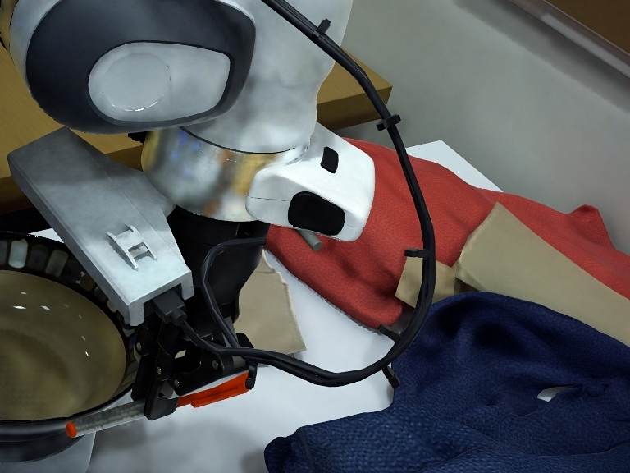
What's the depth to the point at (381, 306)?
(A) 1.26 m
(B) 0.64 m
A
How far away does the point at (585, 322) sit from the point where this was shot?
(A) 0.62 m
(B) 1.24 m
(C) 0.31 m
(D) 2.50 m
B
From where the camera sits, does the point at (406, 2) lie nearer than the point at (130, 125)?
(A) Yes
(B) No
B
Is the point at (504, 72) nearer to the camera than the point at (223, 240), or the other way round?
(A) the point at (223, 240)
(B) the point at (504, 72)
A
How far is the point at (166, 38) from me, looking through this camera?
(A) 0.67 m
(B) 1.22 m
A
